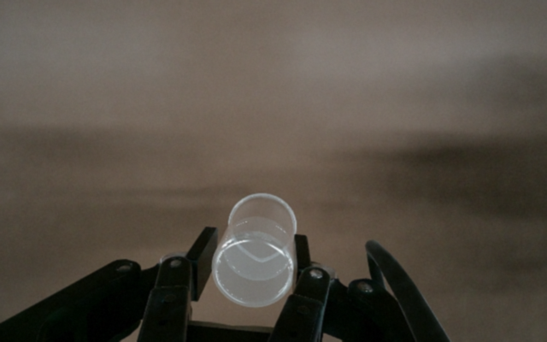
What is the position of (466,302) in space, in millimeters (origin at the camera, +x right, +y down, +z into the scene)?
(209, 142, 302)

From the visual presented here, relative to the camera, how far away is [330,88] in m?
0.234

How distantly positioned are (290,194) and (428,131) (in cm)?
13.6

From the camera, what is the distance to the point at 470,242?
28.3cm

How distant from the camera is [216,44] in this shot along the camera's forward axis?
21.8 cm

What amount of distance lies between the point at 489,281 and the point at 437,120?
19.1 cm

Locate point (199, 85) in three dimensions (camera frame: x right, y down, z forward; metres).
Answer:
(-0.060, -0.070, 0.225)

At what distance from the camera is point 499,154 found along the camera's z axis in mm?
260

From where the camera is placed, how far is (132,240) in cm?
25.5

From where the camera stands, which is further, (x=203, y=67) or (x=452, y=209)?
(x=452, y=209)

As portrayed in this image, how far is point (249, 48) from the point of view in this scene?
0.725 feet

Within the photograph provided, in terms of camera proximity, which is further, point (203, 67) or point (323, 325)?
point (203, 67)

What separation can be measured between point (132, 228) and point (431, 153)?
0.281 meters

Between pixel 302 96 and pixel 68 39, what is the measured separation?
185 mm

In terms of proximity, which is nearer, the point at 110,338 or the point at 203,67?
the point at 110,338

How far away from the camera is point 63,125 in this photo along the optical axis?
8.88 inches

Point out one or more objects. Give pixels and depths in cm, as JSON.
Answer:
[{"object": "small clear cup", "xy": [249, 257], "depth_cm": 13.9}]

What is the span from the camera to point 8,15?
204 millimetres
